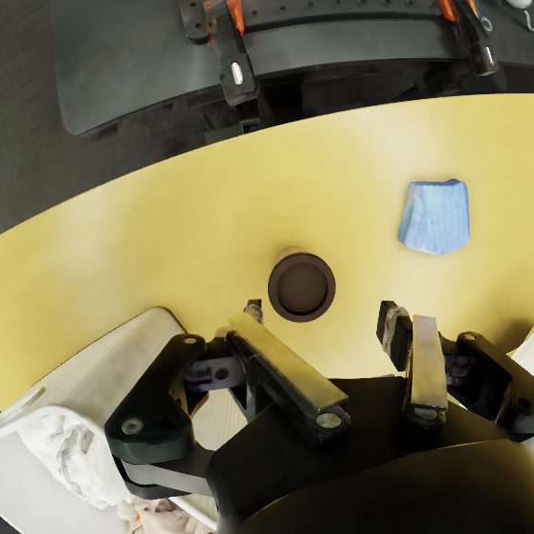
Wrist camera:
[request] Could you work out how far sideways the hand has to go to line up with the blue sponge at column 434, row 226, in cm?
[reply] My estimate is 11.1 centimetres right.
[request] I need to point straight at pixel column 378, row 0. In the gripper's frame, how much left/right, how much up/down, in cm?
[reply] It's 7.3 centimetres right and 25.2 centimetres up in the gripper's frame.
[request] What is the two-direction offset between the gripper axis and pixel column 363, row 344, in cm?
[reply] The sideways and vertical offset from the gripper's axis to pixel column 363, row 344 is 6.3 centimetres right and 7.6 centimetres down.
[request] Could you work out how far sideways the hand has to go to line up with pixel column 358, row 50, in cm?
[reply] My estimate is 5.2 centimetres right.
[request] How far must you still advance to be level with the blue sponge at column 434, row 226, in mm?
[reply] About 84 millimetres.
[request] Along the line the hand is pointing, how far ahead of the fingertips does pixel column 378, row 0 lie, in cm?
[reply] Roughly 11.0 centimetres.
